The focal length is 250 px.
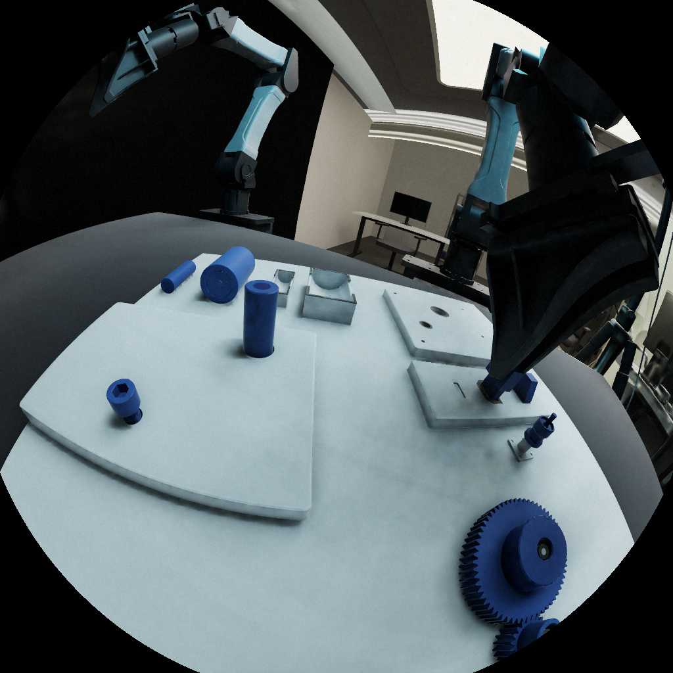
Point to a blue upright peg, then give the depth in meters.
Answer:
[255,313], 0.108 meters

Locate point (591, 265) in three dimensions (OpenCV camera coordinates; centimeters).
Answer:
(10.7, -3.0, 6.3)

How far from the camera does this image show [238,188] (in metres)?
0.46

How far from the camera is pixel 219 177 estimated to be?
0.43 meters

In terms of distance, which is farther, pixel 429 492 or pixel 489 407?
pixel 489 407

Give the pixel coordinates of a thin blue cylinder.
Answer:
(181, 273)

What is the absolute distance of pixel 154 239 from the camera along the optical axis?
1.059 ft

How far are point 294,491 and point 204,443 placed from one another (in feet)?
0.12

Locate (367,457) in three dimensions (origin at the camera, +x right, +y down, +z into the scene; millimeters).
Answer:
(14, 54, 103)

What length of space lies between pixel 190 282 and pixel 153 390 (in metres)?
0.15

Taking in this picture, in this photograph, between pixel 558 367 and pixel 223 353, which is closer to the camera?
pixel 223 353

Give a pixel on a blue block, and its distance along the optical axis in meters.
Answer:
[512, 377], 0.125 meters

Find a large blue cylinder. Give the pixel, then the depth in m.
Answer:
[213, 284], 0.175 m

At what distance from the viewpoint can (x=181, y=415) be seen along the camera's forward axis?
0.08 meters

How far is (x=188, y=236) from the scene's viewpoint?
0.36 meters

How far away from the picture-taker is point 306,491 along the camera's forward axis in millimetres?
72

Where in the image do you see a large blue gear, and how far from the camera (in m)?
(512, 545), 0.054 m

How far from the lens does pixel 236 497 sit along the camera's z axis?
6.4 cm

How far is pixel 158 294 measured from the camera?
0.575 feet

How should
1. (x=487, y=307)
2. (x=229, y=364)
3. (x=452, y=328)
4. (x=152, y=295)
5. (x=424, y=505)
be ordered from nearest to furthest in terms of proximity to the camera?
1. (x=424, y=505)
2. (x=229, y=364)
3. (x=152, y=295)
4. (x=452, y=328)
5. (x=487, y=307)

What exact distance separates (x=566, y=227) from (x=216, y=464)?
176mm

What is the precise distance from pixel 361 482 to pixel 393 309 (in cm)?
16.8
